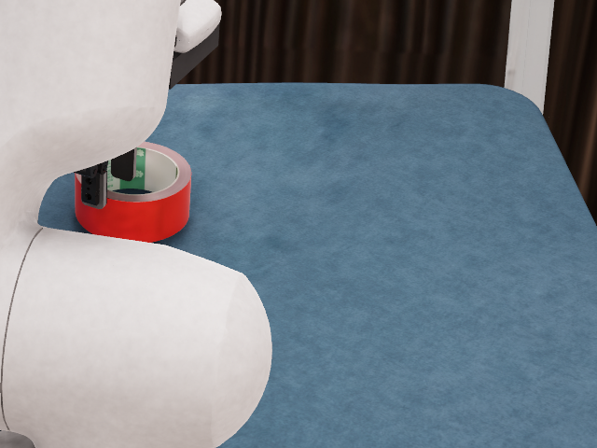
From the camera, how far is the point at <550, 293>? Approximately 1.67 m.
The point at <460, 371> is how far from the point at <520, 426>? Around 0.08 m.
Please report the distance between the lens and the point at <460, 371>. Its depth is about 1.56 m.
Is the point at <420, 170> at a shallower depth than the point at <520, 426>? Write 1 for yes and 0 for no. 0
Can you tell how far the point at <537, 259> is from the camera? Around 1.71 m.
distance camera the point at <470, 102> The depth is 1.95 m.
